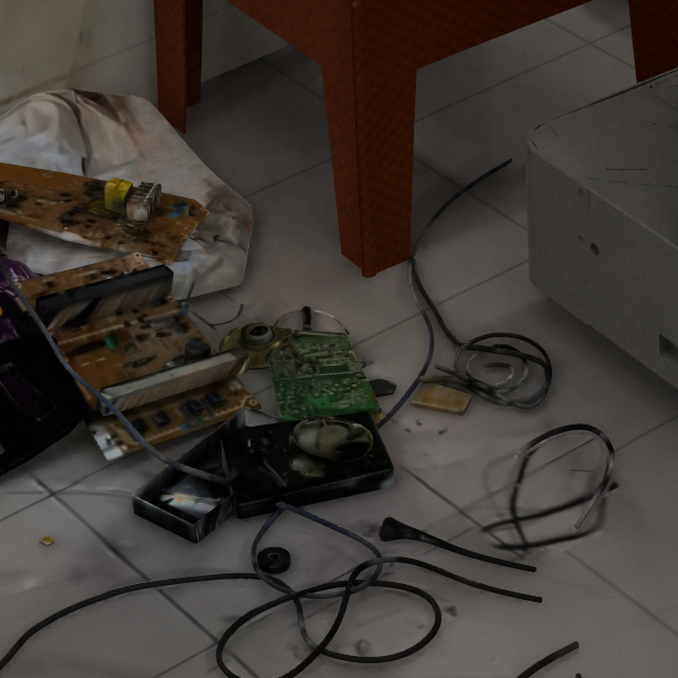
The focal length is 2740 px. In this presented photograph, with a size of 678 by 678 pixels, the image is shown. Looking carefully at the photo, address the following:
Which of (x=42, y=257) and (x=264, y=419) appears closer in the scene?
(x=264, y=419)

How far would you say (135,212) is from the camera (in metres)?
3.332

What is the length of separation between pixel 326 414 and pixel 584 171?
399 millimetres

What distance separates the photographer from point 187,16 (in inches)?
144.12

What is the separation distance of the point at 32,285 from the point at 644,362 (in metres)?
0.724

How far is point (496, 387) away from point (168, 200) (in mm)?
519

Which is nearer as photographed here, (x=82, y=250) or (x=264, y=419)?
(x=264, y=419)

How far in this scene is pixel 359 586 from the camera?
112.73 inches

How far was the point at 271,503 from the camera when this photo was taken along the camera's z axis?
2.993 metres

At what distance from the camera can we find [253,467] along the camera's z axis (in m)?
3.016

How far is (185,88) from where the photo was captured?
11.920ft

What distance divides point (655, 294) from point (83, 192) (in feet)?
2.562

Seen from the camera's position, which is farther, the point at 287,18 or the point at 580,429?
the point at 287,18

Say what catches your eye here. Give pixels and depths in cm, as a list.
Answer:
- black speaker box (264, 456): 302.6 cm
- brown circuit board (146, 213): 332.7 cm
- tan block (446, 401): 313.9 cm

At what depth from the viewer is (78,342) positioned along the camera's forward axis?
3.175 m

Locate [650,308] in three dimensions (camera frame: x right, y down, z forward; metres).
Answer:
(0.345, -0.033, 3.039)

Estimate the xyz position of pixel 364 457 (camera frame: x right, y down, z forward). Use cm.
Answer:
(2.9, 13.1, 302.7)

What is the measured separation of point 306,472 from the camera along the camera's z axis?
3012mm
